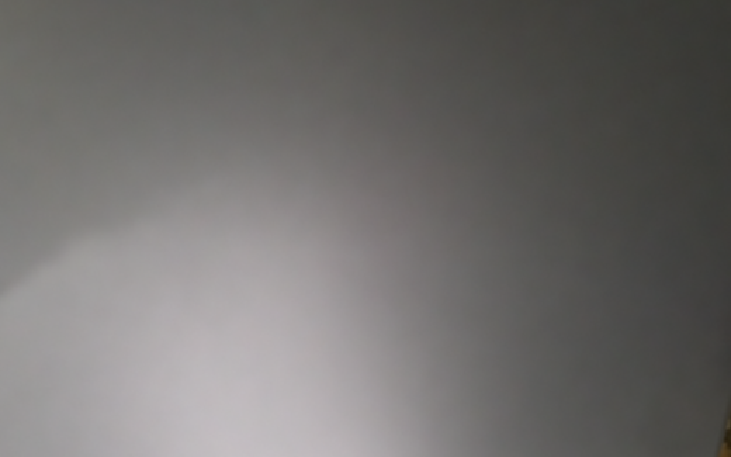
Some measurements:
Estimate the distance between the camera and the spot at (378, 163).
a) 4.1 centimetres b) 7.6 centimetres c) 2.2 centimetres
b
How far back from the lens is the spot at (14, 300)?
a) 4.1 centimetres b) 8.4 centimetres c) 5.9 centimetres
b
Is the spot at (495, 425) nearer to the point the photo was taken from than the spot at (406, 87)?
a) Yes b) No
b
Please report the distance between the lens and the spot at (82, 65).
a) 18.8 centimetres b) 7.1 centimetres c) 30.7 centimetres d) 11.5 centimetres
b
How far does the spot at (111, 290) lie from the point of view of this shot?
a) 8.3 centimetres b) 17.4 centimetres c) 4.0 centimetres d) 1.9 centimetres
a
